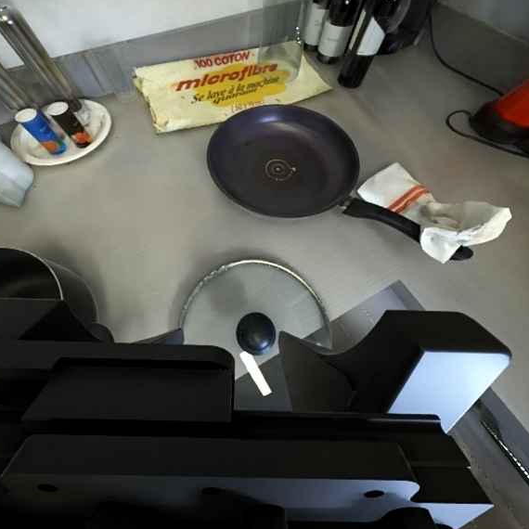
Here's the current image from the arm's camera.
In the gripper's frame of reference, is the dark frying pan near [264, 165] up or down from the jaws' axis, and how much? 2.0 in up.
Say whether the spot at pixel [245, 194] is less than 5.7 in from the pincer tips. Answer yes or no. No.
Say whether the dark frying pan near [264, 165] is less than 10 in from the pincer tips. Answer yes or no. No.
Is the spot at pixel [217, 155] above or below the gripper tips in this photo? Above.
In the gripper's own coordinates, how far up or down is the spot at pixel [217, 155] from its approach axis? 2.8 in up.
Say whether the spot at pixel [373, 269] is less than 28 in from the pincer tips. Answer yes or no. Yes.
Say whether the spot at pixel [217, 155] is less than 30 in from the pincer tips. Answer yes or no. Yes.
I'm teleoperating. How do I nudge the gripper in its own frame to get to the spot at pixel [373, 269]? 10.0 in right; 4.3 in down; 9.1 in forward.
